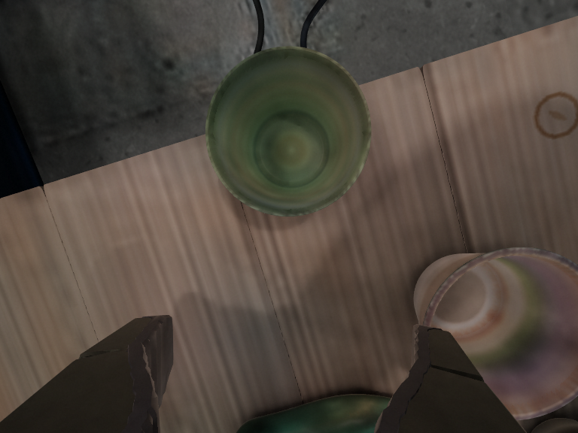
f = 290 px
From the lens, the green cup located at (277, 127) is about 20.1 centimeters away.
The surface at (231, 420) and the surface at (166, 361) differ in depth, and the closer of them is the surface at (166, 361).
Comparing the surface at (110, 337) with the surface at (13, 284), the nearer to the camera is the surface at (110, 337).
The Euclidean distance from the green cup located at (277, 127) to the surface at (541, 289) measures 19.7 centimeters.
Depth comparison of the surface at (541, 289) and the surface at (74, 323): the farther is the surface at (74, 323).
